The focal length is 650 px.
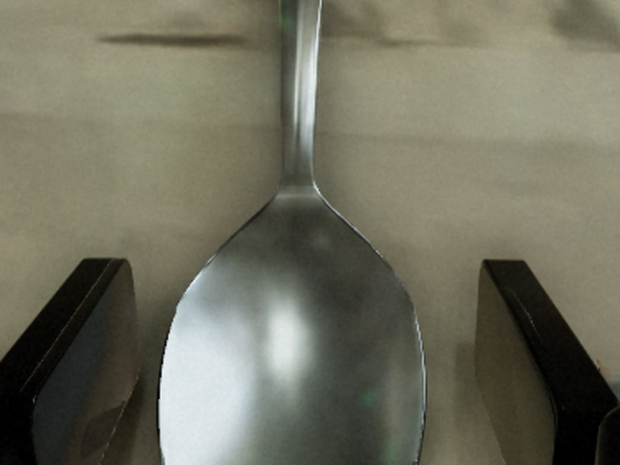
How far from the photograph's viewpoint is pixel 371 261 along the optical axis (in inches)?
4.59

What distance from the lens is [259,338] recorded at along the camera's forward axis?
0.114 meters

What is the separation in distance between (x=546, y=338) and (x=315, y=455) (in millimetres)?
41

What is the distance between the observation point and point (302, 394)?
0.353 feet

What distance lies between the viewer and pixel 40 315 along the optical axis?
86 mm

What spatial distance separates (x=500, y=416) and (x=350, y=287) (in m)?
0.035

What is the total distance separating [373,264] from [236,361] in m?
0.029

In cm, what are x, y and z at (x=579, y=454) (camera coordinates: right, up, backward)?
(2.8, -2.2, -6.7)

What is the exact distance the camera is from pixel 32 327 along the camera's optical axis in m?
0.084

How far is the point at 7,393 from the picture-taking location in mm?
72

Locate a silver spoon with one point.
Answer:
(251,447)

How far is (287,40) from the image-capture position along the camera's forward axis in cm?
12.6

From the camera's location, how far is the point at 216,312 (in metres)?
0.114

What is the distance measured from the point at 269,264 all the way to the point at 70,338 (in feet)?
0.145

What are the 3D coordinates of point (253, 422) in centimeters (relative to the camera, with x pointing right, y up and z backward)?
(-0.9, -2.9, -10.4)
